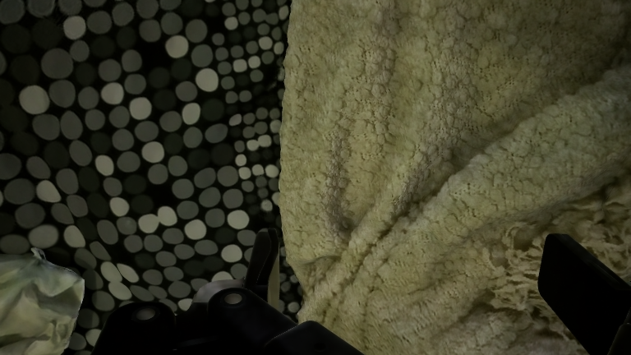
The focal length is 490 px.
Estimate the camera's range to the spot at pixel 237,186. 50 cm
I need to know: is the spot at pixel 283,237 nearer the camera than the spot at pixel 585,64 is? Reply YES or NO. NO
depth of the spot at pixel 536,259 43 cm
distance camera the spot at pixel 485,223 41 cm
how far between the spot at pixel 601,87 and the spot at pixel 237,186 33 cm
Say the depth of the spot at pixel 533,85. 41 cm
